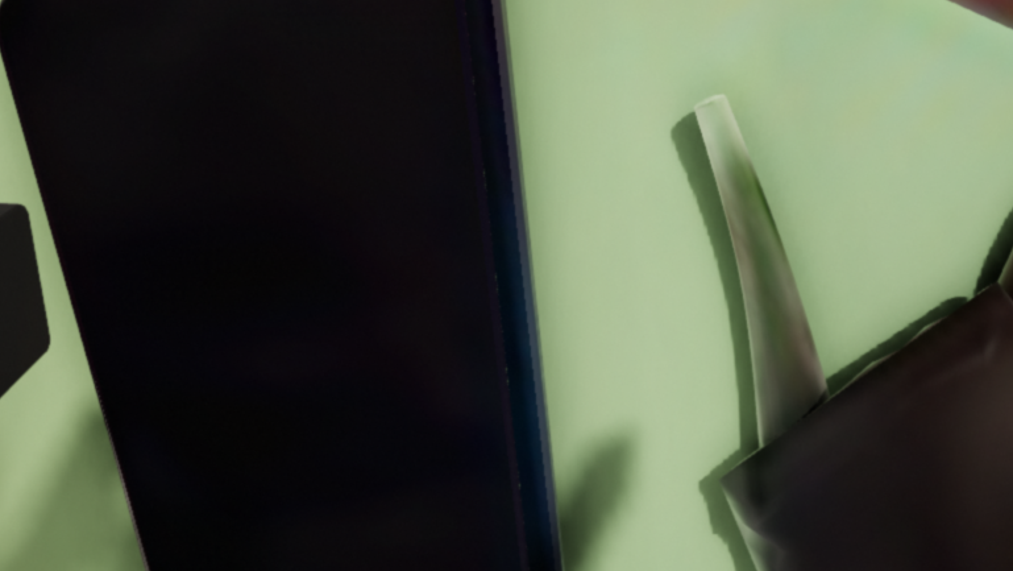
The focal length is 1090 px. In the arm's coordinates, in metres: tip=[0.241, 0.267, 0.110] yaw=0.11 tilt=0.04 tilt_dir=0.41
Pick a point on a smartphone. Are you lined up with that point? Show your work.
Smartphone: pixel (256, 202)
Going straight down, the gripper lands at: (552, 58)
Offset right in the image ≈ -0.047 m
Offset up in the image ≈ -0.021 m
Image right, in the arm's axes = (cos(yaw), sin(yaw)) = (cos(0.11), sin(0.11)) = (0.994, 0.110)
Image up, in the arm's axes = (-sin(yaw), cos(yaw)) = (-0.110, 0.994)
Move = offset right × image right + offset up × image up = -0.047 × (0.994, 0.110) + (-0.021) × (-0.110, 0.994) = (-0.044, -0.026) m
Goal = tip + move = (0.241, 0.267) + (-0.044, -0.026) = (0.197, 0.241) m
Distance to move = √((-0.044)² + (-0.026)²) = 0.051 m
Lined up (within 0.02 m)? 0.051 ≥ 0.02, so no
